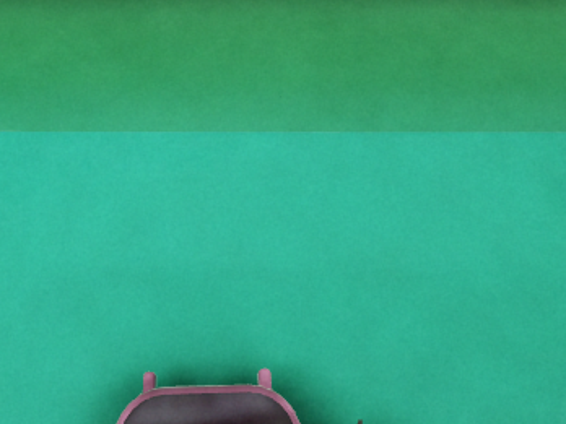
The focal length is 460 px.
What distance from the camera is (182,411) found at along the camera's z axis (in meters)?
0.088

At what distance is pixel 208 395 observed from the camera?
90mm

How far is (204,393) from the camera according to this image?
0.295ft

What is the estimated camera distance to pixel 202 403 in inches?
3.50

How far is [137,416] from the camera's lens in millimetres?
86

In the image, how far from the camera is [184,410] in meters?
0.088

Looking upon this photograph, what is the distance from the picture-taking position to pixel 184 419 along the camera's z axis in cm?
8.7

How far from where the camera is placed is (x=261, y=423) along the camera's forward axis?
0.089 metres
